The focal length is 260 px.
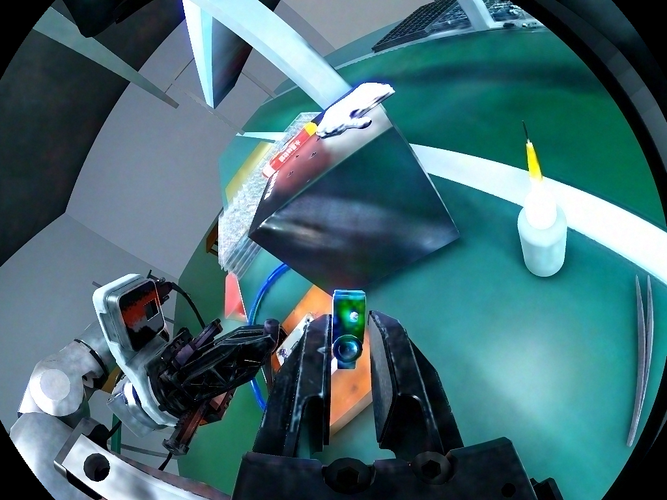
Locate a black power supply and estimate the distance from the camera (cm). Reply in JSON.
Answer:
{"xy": [340, 206], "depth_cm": 18.5}

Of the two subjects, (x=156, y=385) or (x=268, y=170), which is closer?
(x=156, y=385)

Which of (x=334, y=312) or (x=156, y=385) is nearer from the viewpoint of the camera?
(x=334, y=312)

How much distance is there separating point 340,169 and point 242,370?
5.45 inches

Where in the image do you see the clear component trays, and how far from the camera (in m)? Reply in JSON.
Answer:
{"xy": [247, 250], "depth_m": 0.510}

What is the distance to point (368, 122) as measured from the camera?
160 mm

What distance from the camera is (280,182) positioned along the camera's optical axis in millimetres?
230

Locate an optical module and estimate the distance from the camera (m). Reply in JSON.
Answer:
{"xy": [352, 311], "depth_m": 0.098}

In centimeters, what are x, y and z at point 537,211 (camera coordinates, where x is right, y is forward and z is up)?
(11.5, 11.3, 2.2)

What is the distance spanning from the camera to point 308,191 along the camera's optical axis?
175 millimetres

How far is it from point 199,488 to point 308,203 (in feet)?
1.037

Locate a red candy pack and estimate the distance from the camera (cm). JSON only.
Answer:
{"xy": [280, 157], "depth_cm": 26.2}

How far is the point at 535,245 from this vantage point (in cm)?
12.5

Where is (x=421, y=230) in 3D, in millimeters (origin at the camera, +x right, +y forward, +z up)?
(71, 201, 16)

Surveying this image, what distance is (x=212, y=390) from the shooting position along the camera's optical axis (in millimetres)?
129

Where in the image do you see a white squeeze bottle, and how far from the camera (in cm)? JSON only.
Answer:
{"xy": [550, 243], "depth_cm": 11.7}

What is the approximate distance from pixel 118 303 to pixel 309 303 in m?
0.212

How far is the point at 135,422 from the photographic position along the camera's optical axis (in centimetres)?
14.0

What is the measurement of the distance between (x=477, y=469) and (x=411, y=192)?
174 millimetres

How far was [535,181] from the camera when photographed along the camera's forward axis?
100 millimetres

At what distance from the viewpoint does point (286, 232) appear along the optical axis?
0.664ft

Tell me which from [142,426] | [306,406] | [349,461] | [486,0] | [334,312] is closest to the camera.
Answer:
[349,461]
